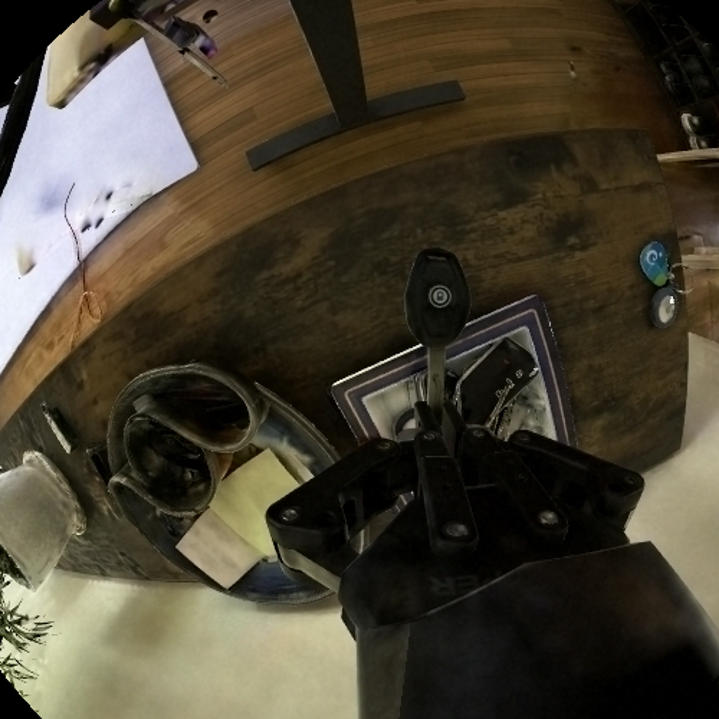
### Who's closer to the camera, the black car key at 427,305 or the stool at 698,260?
black car key

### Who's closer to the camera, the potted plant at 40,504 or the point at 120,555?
potted plant at 40,504

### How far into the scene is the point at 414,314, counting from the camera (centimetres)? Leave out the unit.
14.9

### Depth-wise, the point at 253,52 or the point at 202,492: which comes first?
point at 202,492

